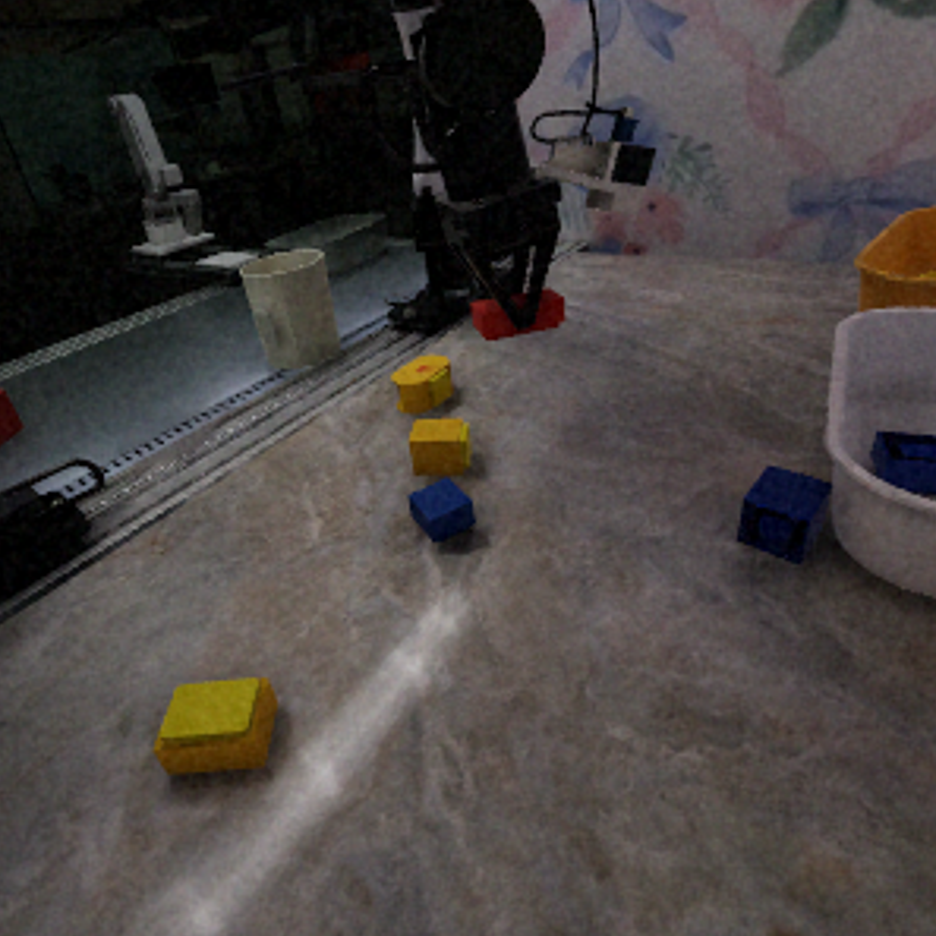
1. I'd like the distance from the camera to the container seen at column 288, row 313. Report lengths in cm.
62.7
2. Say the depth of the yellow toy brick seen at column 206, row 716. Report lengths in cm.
26.2
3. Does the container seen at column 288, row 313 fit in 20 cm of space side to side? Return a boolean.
True
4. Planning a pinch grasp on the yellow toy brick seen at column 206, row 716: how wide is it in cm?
5.1
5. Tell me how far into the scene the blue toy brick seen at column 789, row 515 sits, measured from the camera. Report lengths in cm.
30.1
